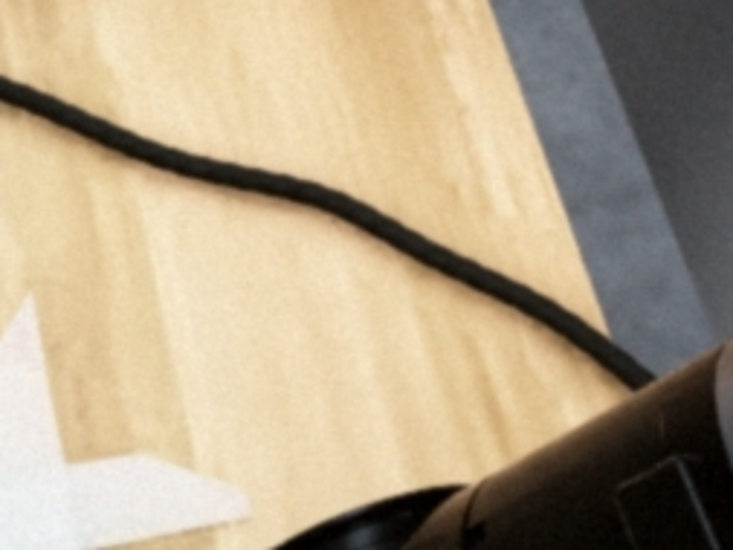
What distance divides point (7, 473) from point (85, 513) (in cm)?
3.1

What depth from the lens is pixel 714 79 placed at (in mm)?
1346

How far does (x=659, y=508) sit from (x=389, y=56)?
42.5cm

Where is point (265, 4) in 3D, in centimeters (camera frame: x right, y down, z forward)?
(-4.1, -10.9, 62.9)

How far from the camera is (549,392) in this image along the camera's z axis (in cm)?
56.2

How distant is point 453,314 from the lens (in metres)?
0.573

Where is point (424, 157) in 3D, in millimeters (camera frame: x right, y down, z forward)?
(22, -45, 603)

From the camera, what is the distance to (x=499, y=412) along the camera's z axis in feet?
1.825

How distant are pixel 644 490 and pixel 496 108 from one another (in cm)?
41.0

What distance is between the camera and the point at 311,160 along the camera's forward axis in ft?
1.958

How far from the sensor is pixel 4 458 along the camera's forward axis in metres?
0.523

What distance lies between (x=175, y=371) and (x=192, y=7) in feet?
0.530

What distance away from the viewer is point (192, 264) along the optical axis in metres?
0.569

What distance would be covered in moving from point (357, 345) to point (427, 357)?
2.5cm

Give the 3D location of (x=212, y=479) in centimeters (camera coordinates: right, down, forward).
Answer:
(-5.2, 7.0, 53.1)

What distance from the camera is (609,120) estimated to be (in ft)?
5.031

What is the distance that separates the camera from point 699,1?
1.348 meters
